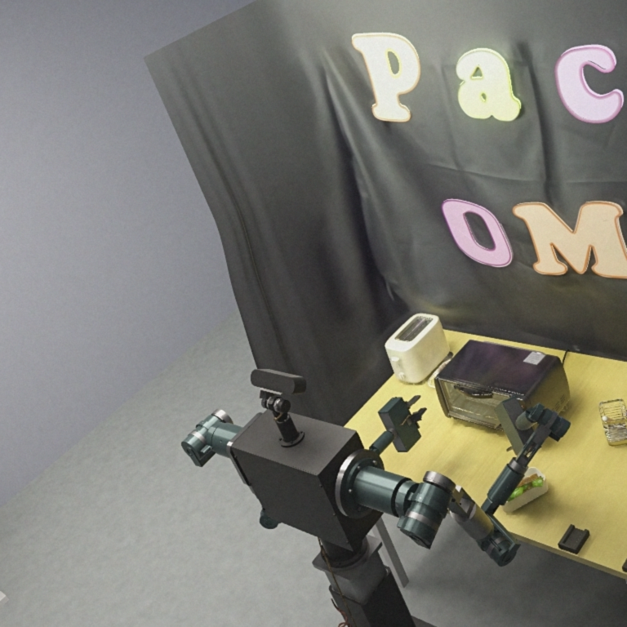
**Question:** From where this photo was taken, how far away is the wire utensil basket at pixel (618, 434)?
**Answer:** around 8 ft

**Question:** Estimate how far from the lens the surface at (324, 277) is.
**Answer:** around 11 ft

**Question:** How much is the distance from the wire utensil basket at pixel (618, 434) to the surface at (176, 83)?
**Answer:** around 6 ft

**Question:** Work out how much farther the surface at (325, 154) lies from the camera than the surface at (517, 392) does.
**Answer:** around 2 ft

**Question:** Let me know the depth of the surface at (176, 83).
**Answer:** around 9 ft

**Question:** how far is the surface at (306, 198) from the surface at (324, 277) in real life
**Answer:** around 1 ft

